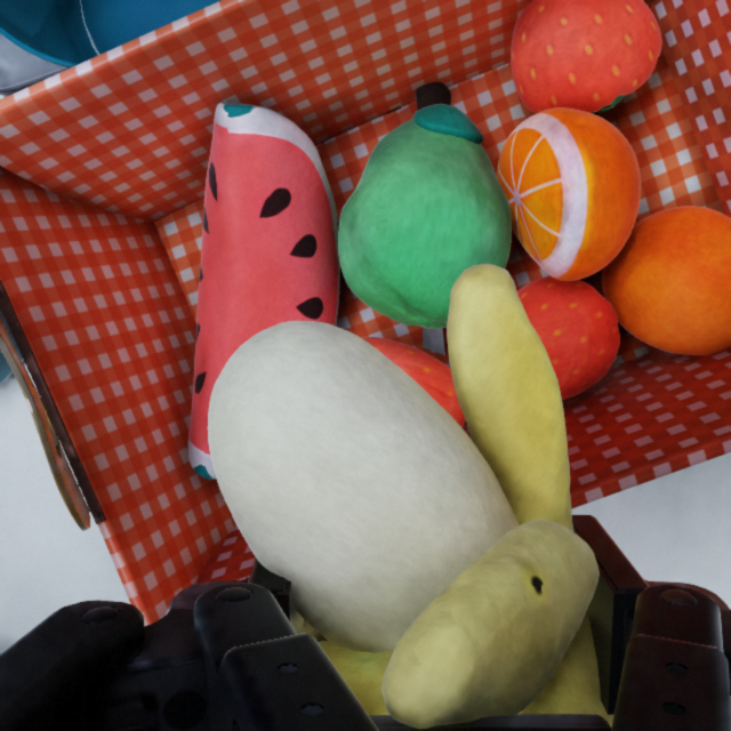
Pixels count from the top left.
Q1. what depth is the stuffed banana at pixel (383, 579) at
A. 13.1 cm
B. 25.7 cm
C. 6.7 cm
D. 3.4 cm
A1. A

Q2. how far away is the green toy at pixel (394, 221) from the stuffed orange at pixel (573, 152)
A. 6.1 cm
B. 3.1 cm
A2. A

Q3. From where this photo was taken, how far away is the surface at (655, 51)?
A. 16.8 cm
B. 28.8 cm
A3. B

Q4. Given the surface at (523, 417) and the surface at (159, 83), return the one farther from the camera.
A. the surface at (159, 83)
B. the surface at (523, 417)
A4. A

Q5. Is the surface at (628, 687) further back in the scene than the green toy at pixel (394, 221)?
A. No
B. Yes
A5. A

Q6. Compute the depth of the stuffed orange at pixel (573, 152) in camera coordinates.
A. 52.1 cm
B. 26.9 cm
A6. B

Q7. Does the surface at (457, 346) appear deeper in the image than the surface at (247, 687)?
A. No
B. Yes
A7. B

